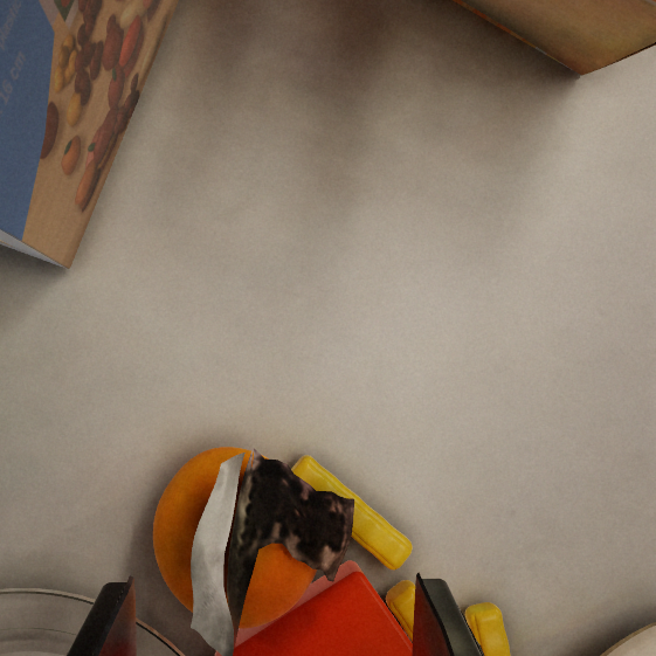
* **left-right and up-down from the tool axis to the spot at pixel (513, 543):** right 9.2 cm, down 2.8 cm
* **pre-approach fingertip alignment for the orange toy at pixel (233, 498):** left 1.2 cm, up 1.4 cm
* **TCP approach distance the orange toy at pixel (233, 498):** 2.7 cm
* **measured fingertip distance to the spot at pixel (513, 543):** 12.6 cm
